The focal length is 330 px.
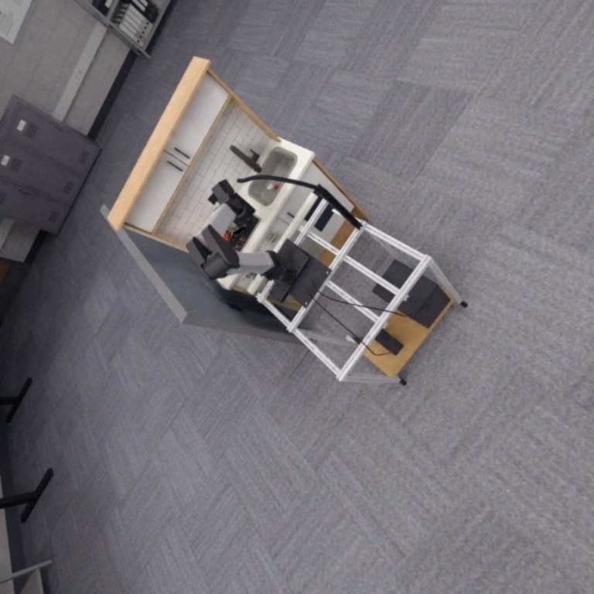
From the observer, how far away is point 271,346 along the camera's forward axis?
2.017 metres

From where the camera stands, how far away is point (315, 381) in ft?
5.886

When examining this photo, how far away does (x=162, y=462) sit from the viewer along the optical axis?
7.649ft

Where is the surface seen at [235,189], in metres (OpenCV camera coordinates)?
(-0.279, -0.486, 1.492)

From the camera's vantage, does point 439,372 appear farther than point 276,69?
No

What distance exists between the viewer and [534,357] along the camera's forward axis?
1.282 meters

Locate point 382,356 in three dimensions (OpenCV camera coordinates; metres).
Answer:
(0.397, 0.275, 1.528)

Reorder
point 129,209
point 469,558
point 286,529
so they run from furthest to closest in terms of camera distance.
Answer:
point 286,529 → point 469,558 → point 129,209

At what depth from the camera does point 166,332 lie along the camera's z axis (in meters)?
2.638

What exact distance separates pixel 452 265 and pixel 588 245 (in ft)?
1.577

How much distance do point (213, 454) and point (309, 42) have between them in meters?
2.973

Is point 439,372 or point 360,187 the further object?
point 360,187

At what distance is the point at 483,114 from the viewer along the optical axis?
1601 mm

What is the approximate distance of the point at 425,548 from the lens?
134.3cm

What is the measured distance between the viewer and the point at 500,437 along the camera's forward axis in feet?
4.222

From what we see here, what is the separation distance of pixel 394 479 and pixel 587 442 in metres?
0.726

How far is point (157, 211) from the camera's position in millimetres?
1256

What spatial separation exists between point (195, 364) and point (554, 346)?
6.762ft

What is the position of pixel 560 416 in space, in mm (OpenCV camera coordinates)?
(961, 436, 1201)

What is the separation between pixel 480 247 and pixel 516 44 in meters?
1.025

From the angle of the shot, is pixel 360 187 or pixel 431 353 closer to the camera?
pixel 431 353

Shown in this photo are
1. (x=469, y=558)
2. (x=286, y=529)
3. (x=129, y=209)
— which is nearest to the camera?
(x=129, y=209)

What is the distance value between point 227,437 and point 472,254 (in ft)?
5.649
